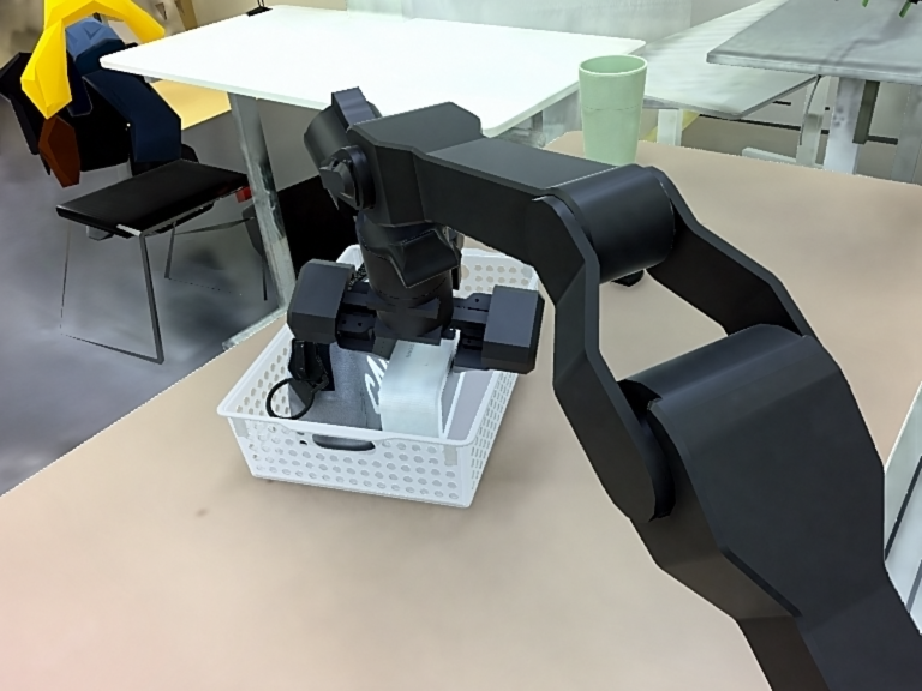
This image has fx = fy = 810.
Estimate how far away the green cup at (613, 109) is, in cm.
103.6
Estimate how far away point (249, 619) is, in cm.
56.3
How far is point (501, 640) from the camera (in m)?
0.533
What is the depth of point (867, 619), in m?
0.247
